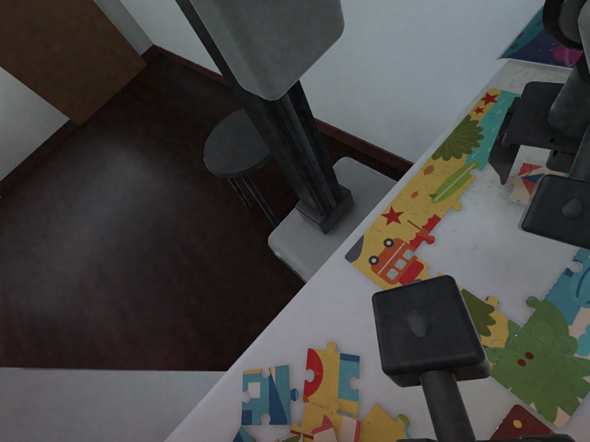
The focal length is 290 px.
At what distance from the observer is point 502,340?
262 millimetres

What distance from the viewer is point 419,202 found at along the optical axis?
1.145 ft

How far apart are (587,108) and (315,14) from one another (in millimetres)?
311

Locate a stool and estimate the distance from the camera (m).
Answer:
(222, 157), 0.978 m

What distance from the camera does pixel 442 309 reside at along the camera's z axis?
0.418 feet

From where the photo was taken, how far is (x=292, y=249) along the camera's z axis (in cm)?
100.5

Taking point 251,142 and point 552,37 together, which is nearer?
point 552,37

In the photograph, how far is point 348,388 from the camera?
286 mm

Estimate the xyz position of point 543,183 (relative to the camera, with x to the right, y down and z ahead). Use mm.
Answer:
(169, -26, 194)

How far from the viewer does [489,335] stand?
26.7cm

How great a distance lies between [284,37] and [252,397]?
0.427 meters

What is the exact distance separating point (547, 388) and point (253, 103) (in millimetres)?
571

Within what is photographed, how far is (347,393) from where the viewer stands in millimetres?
284

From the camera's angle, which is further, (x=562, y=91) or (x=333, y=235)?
(x=333, y=235)

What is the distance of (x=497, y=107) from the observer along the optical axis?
372mm

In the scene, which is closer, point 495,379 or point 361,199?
point 495,379

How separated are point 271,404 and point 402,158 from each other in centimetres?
107.1

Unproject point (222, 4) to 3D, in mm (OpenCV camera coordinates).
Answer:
(-76, -227, 300)
